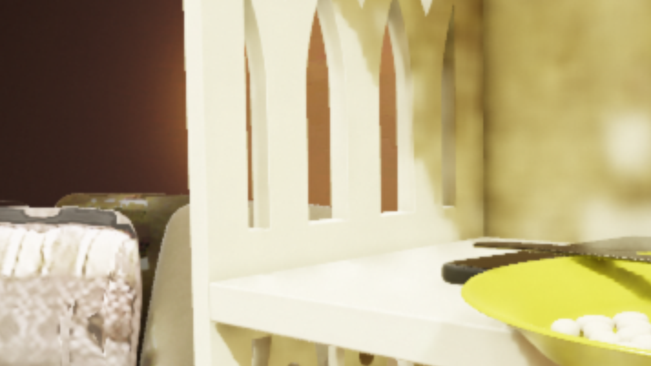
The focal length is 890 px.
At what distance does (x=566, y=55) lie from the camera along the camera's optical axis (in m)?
0.548

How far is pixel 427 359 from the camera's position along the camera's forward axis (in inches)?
13.18

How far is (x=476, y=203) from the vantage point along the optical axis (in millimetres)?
585

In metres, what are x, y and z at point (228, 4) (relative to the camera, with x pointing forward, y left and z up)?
(0.426, 0.047, 0.085)

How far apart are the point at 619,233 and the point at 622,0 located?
0.133m

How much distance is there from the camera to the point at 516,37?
1.870 feet

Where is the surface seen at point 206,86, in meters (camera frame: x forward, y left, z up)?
(0.417, 0.056, 0.045)

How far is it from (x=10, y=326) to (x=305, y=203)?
1.348m

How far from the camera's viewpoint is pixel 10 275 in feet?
5.509

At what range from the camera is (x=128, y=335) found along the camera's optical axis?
1.693 m

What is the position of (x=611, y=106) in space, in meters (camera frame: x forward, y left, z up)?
(0.531, -0.164, 0.044)

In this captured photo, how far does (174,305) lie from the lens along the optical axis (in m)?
1.728

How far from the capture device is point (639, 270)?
0.354 metres

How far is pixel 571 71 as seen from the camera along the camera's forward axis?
547 millimetres
